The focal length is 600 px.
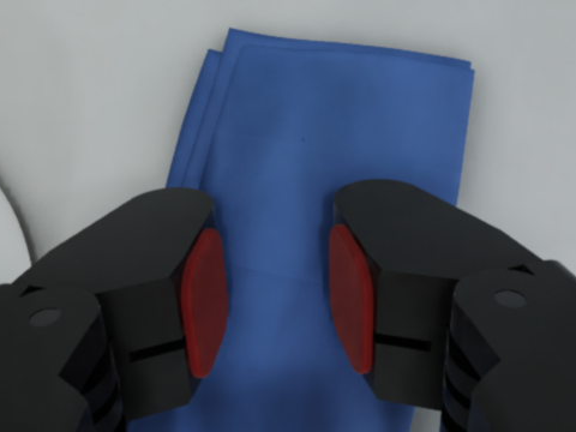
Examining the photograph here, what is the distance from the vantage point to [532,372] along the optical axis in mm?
99

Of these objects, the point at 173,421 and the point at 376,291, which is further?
the point at 173,421

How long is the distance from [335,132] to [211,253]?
0.072 meters

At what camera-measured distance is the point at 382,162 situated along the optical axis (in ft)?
0.653

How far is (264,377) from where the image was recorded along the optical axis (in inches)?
7.17

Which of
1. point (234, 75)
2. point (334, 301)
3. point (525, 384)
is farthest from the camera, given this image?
point (234, 75)

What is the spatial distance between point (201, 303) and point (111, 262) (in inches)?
0.92

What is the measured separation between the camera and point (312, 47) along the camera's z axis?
0.715 feet

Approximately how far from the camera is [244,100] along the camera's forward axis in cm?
21.1

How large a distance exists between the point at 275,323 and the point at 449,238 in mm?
68

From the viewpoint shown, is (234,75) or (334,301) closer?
(334,301)

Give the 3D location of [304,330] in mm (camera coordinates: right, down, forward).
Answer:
(5, 36, 187)

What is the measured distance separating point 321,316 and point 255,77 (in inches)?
3.43

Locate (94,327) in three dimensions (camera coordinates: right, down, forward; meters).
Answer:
(-0.038, 0.022, 0.116)

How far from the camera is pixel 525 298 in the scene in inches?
4.64

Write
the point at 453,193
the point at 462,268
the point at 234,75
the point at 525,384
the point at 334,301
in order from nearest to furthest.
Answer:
1. the point at 525,384
2. the point at 462,268
3. the point at 334,301
4. the point at 453,193
5. the point at 234,75

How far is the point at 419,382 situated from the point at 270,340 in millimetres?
57

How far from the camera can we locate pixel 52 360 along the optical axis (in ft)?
0.349

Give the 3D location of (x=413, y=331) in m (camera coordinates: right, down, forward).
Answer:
(0.028, 0.026, 0.136)

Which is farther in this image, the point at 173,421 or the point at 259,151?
the point at 259,151

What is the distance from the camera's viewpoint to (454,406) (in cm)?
12.5

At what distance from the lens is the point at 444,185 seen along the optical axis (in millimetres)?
195

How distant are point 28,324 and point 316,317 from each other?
94 mm
